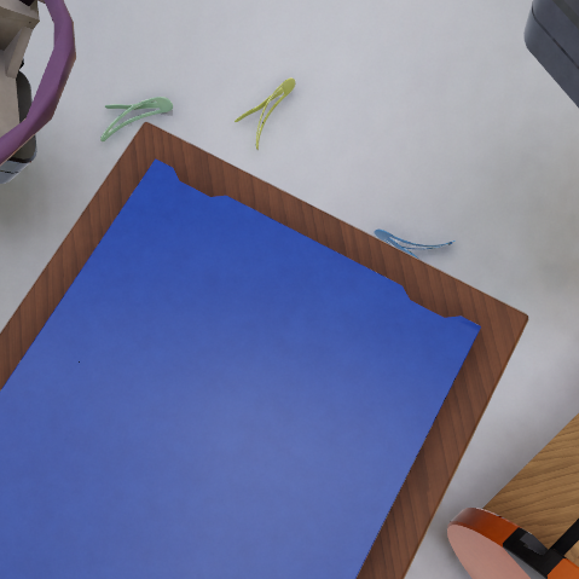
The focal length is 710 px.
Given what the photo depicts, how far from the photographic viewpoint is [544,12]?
17.3cm

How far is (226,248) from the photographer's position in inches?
8.28

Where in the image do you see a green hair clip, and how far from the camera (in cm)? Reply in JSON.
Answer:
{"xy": [164, 106], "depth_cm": 40.6}

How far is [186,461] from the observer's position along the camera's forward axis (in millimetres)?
189

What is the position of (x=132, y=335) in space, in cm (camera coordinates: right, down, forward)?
(-4.5, 1.3, 20.0)

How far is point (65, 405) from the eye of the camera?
0.633ft

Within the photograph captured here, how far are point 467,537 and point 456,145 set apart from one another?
226 millimetres

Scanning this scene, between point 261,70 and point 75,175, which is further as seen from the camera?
point 261,70

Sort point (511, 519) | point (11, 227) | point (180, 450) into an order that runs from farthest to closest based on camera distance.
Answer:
1. point (11, 227)
2. point (511, 519)
3. point (180, 450)

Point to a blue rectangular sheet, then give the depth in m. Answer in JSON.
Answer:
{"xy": [264, 415], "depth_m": 0.194}

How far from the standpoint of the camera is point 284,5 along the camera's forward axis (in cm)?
44.0

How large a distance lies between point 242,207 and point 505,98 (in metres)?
0.265

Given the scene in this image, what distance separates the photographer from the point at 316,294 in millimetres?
207

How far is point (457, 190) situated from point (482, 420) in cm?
12.9

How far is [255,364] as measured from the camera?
199mm

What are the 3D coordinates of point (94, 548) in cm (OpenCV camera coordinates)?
(-5.1, 6.8, 18.1)

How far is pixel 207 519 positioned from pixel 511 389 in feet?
0.749

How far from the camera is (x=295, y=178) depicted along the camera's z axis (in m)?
0.402

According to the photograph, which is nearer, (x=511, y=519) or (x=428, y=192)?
(x=511, y=519)
